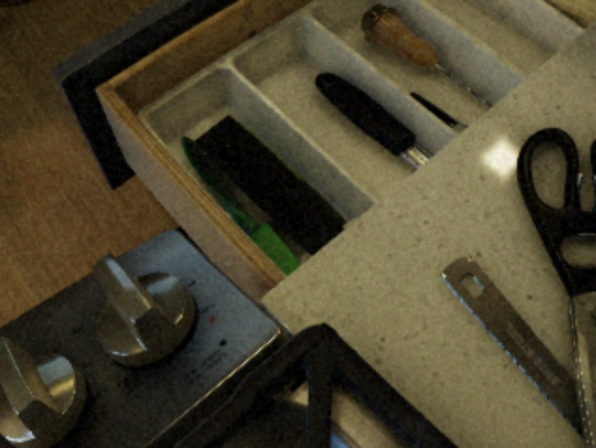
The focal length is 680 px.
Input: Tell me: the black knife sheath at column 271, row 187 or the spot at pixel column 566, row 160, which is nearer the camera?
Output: spot at pixel column 566, row 160
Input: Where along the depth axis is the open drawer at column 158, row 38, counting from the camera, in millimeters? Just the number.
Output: 542
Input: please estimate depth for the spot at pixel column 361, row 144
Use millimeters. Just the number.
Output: 591
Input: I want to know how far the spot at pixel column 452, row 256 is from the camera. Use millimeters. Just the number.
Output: 362
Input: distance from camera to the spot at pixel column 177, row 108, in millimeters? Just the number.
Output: 587
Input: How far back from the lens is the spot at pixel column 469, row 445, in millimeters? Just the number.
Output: 312
